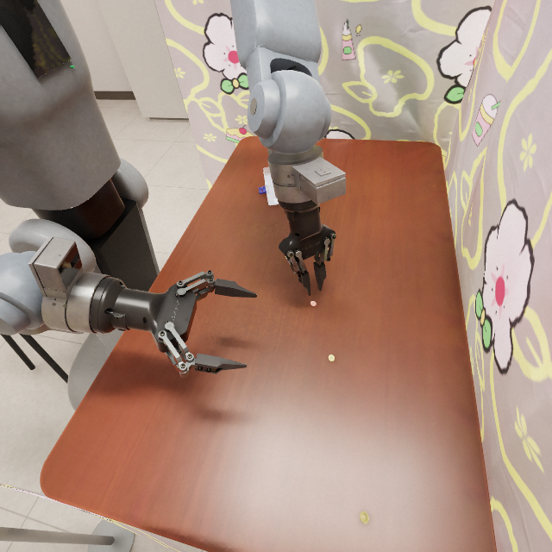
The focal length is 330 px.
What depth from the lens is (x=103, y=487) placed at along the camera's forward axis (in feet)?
1.480

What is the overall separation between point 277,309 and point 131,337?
0.275m

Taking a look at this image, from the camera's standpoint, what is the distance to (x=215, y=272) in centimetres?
69.3

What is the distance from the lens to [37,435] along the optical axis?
1.237 m

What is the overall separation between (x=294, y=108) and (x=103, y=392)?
1.702ft

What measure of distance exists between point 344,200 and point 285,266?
255mm

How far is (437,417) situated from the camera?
471mm

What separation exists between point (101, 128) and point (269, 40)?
0.338 meters

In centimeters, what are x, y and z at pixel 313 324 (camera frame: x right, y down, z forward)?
(6.7, 8.8, 58.9)

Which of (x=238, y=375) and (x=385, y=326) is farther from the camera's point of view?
(x=385, y=326)

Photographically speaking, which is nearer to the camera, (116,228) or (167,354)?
(167,354)

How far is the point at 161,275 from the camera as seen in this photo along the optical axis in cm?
70.0

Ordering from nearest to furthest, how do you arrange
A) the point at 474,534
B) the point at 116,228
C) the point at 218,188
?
the point at 474,534
the point at 116,228
the point at 218,188

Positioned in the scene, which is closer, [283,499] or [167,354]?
[167,354]

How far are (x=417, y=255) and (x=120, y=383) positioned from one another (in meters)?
0.606

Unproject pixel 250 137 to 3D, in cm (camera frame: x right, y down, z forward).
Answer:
(-8.2, -44.9, 106.1)

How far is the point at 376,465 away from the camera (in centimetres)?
43.9

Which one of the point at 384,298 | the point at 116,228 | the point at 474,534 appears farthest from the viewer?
the point at 116,228

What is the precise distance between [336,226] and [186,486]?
0.567 meters

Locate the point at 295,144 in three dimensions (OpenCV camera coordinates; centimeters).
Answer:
(2.4, -16.0, 39.7)

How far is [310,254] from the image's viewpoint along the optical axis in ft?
1.746

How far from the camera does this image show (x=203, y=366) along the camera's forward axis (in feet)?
1.243

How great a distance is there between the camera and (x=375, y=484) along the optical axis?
42.6 cm
